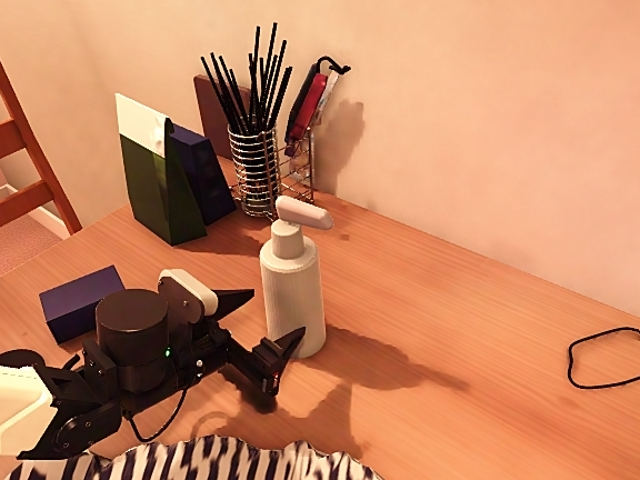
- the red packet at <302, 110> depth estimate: 817 mm
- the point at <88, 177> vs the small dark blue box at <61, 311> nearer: the small dark blue box at <61, 311>
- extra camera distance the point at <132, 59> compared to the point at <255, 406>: 500 mm
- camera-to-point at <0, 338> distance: 680 mm
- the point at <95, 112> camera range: 1330 mm
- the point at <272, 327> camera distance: 620 mm
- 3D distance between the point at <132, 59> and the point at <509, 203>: 819 mm
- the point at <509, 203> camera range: 707 mm
